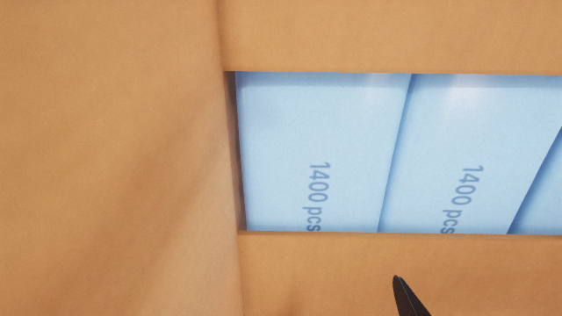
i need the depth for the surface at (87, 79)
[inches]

approximately 2.6 in

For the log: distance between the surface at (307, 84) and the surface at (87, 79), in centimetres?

approximately 10.1 cm

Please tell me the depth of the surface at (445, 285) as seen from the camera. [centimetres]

approximately 22.0 cm

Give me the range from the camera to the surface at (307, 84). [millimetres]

approximately 151 mm

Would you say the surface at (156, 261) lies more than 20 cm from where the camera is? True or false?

false

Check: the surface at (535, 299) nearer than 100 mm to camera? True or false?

false

